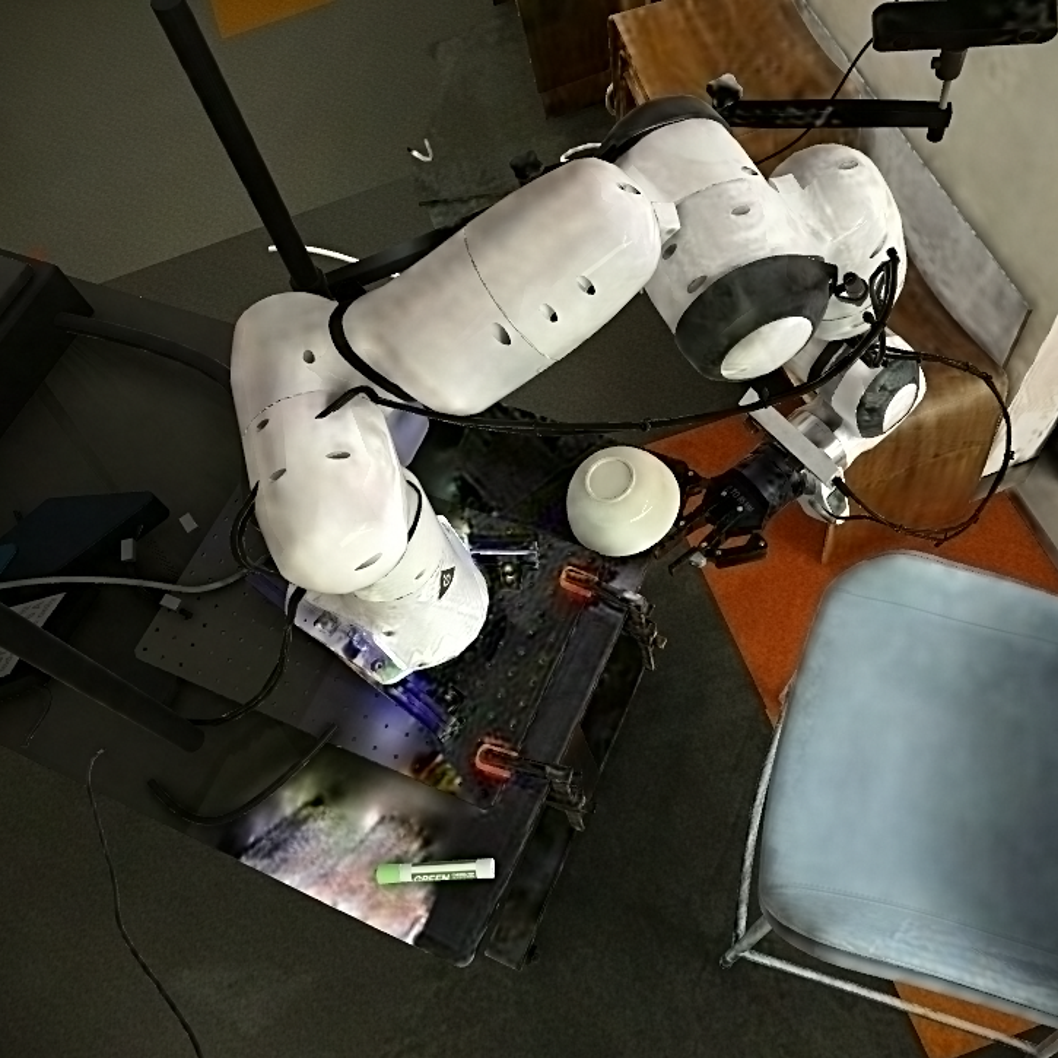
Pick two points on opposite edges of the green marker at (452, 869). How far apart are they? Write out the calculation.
True size ~ 9.4 cm
Endpoints: (400, 872), (494, 868)
Apparent size = sqrt((494 - 400)**2 + (872 - 868)**2) = 94 px
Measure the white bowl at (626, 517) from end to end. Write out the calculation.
True size ~ 12.6 cm
Endpoints: (566, 501), (679, 501)
Apparent size = 679 - 566 = 113 px
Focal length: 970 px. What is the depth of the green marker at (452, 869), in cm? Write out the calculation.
Distance = focal length * true size / apparent size = 970 * 9.4 / 94 = 97.0 cm
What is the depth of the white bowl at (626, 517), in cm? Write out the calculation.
Distance = focal length * true size / apparent size = 970 * 12.6 / 113 = 108.2 cm
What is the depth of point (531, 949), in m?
1.605
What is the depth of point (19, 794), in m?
1.884
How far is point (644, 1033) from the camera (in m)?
1.569
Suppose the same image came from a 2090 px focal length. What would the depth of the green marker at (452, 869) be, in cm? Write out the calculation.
Distance = focal length * true size / apparent size = 2090 * 9.4 / 94 = 209.0 cm
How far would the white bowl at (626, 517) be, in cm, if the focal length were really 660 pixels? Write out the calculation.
Distance = focal length * true size / apparent size = 660 * 12.6 / 113 = 73.6 cm
